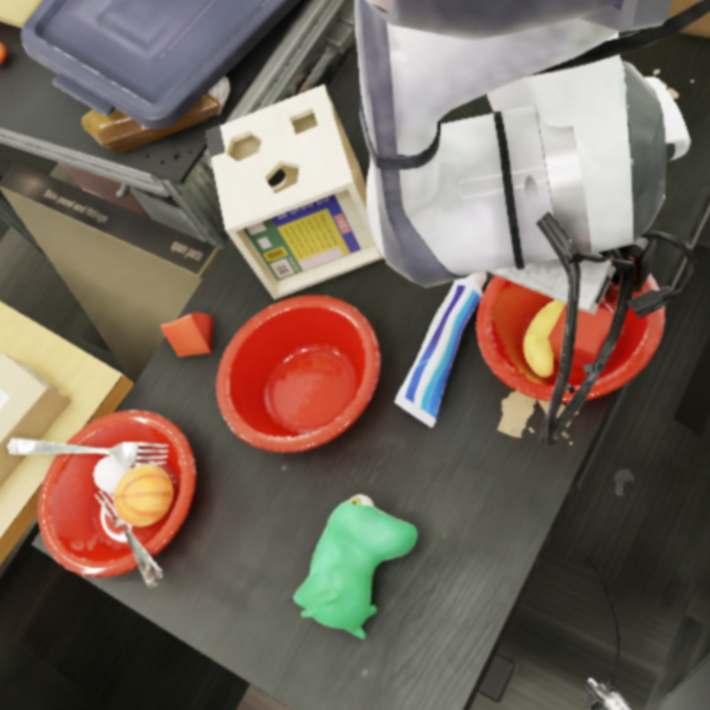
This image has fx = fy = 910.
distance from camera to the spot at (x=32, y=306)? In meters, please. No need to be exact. 2.16m
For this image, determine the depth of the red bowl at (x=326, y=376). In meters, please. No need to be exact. 0.97m
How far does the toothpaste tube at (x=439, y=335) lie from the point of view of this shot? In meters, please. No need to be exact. 0.91m
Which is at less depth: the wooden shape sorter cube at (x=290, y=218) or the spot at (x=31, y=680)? The wooden shape sorter cube at (x=290, y=218)
